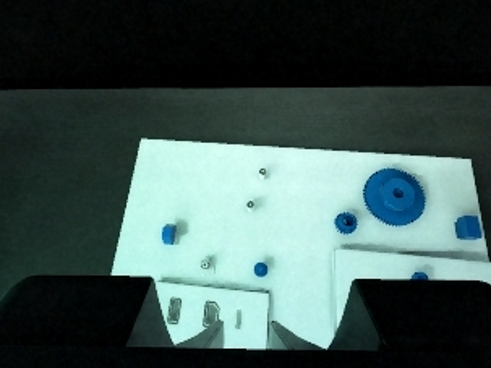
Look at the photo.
fingers to the spot at pixel x=133, y=117 forward along the tool axis ... 325 mm
lateral move to align with the spot at pixel x=310, y=213 ... right by 73 mm
the spot at pixel x=133, y=117 left/right of gripper ... left
fingertip plane to the spot at pixel x=310, y=213 ... 221 mm
